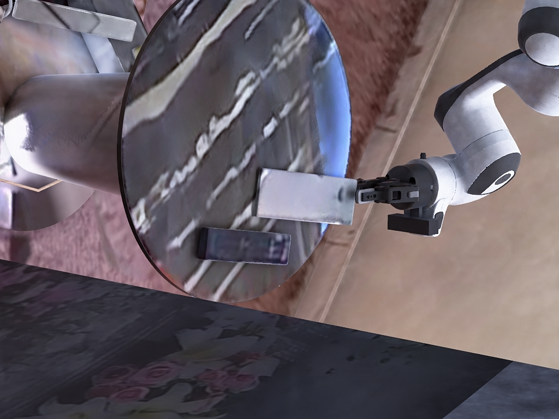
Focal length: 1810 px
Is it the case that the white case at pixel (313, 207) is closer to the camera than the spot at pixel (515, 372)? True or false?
False.

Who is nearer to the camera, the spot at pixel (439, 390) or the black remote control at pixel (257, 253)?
The spot at pixel (439, 390).

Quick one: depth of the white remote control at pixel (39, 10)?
3.01 meters.

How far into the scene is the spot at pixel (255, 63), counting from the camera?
2.73 meters.

